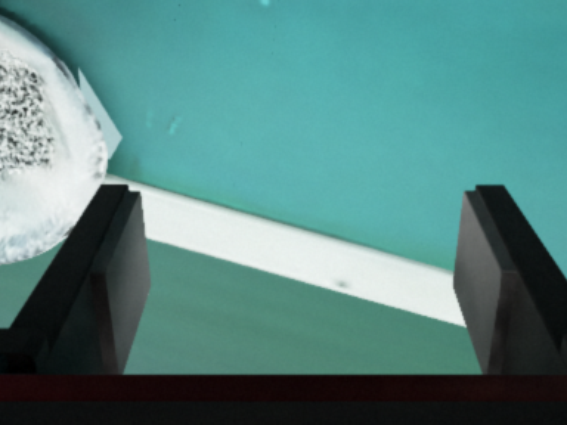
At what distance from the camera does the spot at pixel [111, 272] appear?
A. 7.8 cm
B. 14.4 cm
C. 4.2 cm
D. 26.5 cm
B
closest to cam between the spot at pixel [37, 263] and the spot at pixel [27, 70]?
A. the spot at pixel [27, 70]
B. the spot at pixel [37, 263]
A
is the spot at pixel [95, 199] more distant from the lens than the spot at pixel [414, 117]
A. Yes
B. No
B
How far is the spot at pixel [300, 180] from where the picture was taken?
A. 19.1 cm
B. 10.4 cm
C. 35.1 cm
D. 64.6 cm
C
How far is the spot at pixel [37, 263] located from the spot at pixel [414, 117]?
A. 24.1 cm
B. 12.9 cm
A
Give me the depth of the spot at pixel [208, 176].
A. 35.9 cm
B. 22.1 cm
A
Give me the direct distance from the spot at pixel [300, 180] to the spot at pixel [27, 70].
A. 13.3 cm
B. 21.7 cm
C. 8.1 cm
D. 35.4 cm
A
